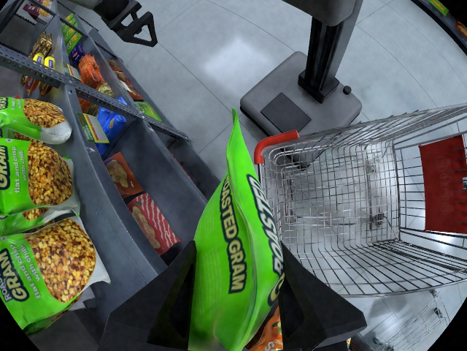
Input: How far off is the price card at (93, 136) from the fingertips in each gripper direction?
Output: left by 30.1 cm, up by 0.7 cm, forward by 25.2 cm
